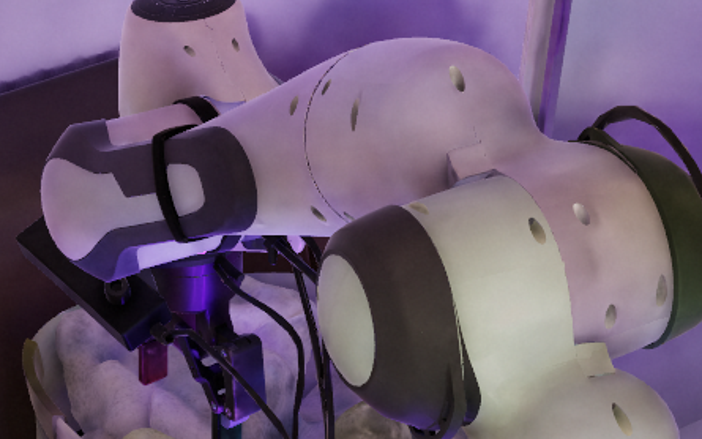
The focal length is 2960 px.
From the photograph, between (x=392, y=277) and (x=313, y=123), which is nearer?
(x=392, y=277)

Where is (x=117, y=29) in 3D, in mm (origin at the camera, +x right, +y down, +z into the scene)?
(-211, -172, 2684)

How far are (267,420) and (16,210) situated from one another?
291 millimetres

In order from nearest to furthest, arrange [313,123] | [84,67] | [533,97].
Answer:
[313,123], [84,67], [533,97]

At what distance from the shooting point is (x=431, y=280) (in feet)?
4.815

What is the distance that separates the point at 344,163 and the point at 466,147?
3.08 inches

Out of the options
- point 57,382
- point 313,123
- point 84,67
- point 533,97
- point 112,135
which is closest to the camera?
point 313,123

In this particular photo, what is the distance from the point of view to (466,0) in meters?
2.935

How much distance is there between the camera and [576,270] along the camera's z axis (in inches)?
58.73

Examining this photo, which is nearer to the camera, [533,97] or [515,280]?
[515,280]

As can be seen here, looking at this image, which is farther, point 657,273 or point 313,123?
point 313,123

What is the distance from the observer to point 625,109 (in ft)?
5.047

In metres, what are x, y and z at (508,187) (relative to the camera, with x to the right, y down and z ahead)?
(0.081, -0.017, 1.514)

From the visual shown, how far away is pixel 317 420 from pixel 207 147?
0.854 meters

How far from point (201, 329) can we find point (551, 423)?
0.591m

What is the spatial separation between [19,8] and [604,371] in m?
1.210

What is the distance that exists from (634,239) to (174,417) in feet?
3.160

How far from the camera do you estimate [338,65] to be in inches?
64.23

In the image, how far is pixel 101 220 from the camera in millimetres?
1803

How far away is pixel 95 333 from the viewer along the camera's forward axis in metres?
2.507

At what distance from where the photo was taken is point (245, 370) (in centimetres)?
201.6

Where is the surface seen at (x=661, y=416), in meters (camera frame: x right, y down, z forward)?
(0.156, 0.099, 1.490)

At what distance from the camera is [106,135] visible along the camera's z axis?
1828 mm
